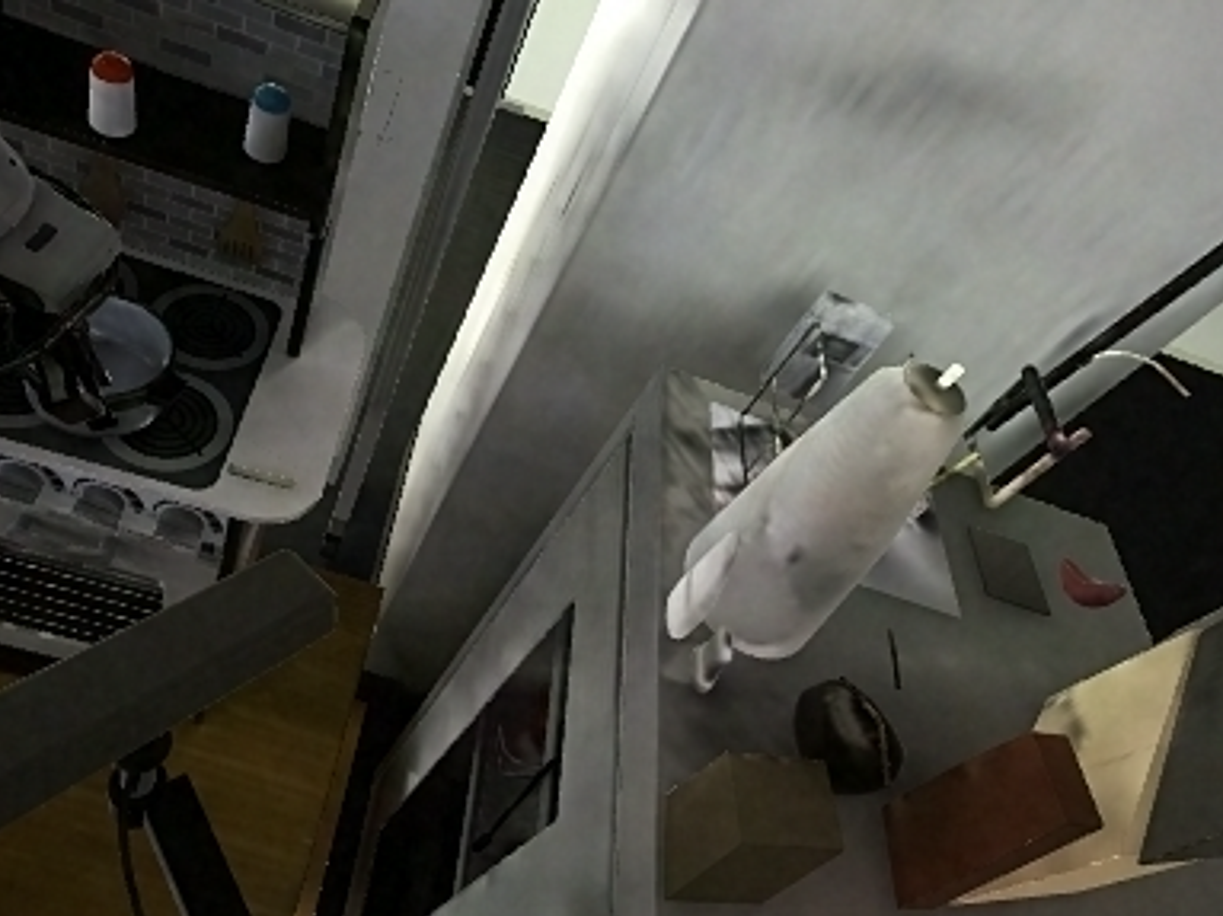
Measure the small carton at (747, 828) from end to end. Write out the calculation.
Actual size ~ 9.2 cm
Edges: (664, 828), (839, 828)
Apparent size = 839 - 664 = 175 px
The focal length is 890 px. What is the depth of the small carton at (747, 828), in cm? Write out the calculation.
Distance from the camera = focal length * actual size / apparent size = 890 * 9.2 / 175 = 46.8 cm
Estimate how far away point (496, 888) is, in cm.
72.6
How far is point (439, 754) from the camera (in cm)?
108.8
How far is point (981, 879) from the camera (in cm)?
48.6
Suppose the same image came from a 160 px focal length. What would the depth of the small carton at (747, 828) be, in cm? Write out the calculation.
Distance from the camera = focal length * actual size / apparent size = 160 * 9.2 / 175 = 8.4 cm
